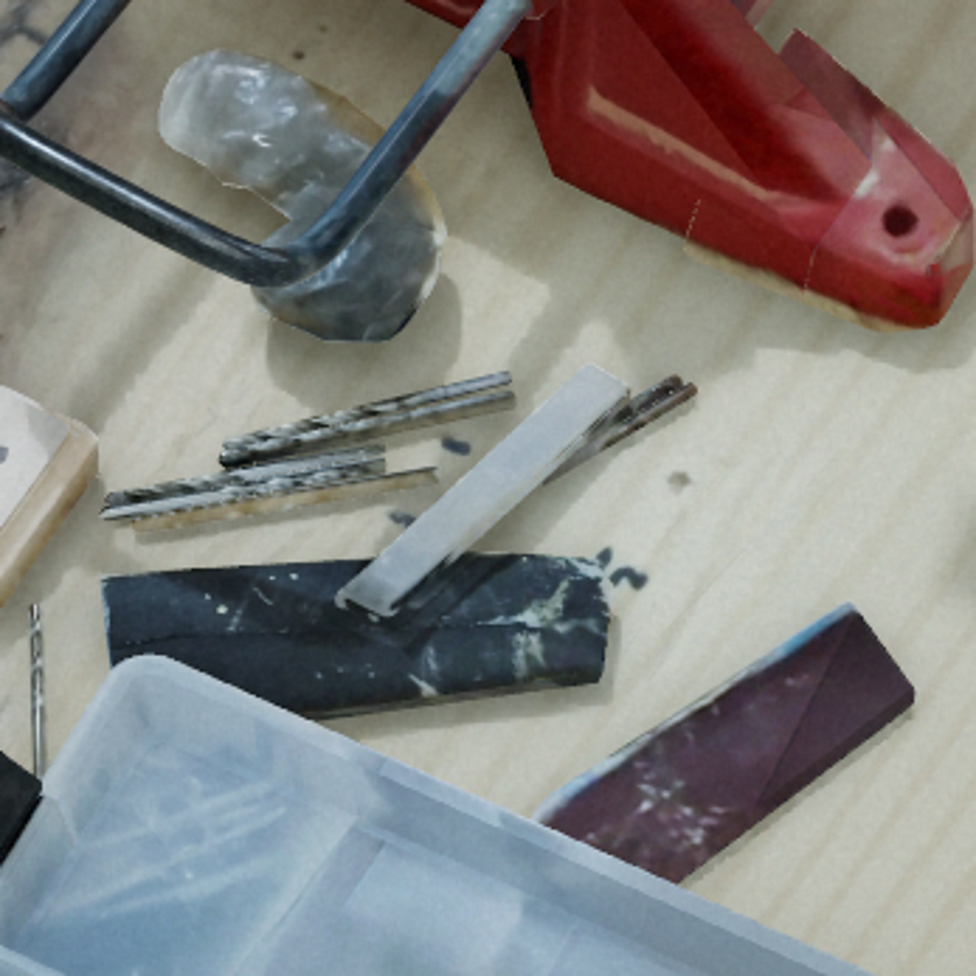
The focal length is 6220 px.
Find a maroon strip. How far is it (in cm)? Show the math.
Location: (780, 704)
Endpoints: (689, 703), (764, 816)
Span in the image = √((764 − 689)² + (816 − 703)²) = 136 px
Real span ≈ 3.4 cm
Depth = focal length × real span / span in the image = 6220 × 3.4 / 136 = 155.5 cm
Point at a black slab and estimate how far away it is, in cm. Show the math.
Location: (240, 631)
Endpoints: (106, 653), (610, 624)
Span in the image = √((610 − 106)² + (653 − 624)²) = 505 px
Real span ≈ 12.0 cm
Depth = focal length × real span / span in the image = 6220 × 12.0 / 505 = 147.8 cm
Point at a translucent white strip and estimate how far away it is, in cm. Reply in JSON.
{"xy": [417, 566], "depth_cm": 148.1}
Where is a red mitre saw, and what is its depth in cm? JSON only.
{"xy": [707, 113], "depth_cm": 151.7}
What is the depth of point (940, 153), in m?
1.553
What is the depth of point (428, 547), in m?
1.486
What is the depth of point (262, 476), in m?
1.508
